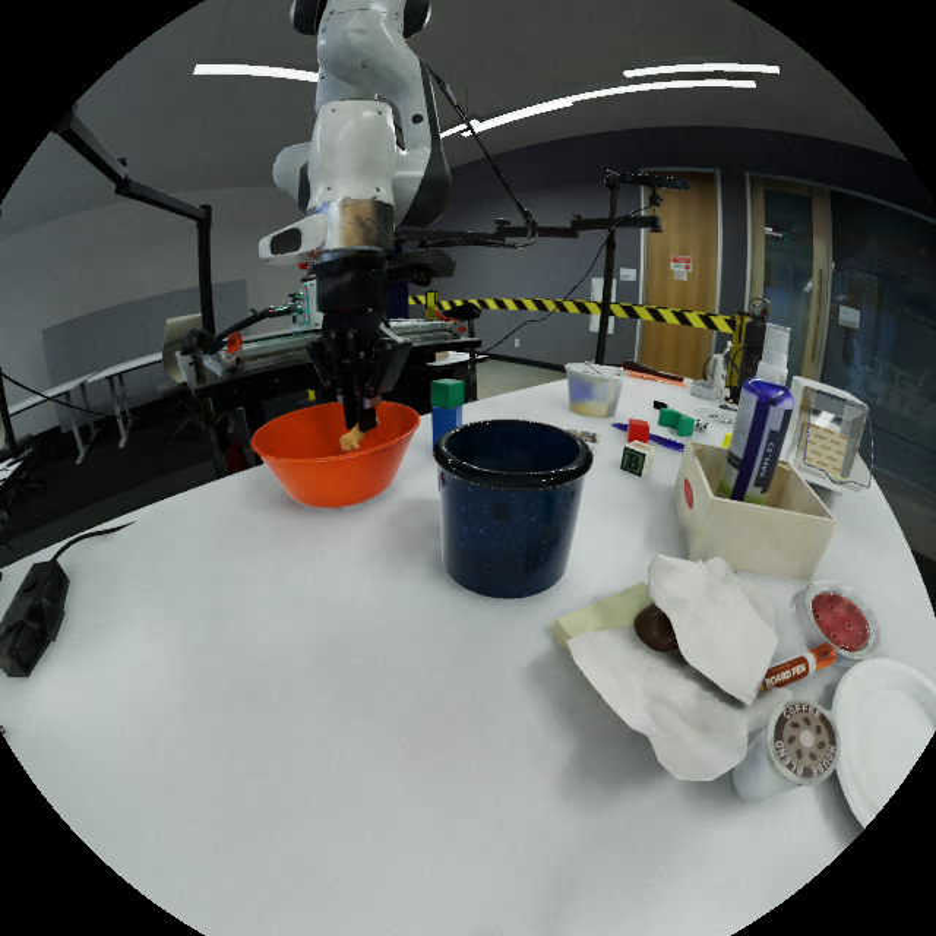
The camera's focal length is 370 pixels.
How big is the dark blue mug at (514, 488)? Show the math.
Physical size ≈ 13.0 cm
Endpoints: (511, 419), (521, 598)
Size in pixels = √((521 − 511)² + (598 − 419)²) = 179 px
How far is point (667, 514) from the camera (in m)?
0.33
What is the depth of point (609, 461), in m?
0.44
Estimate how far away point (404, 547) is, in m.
0.29
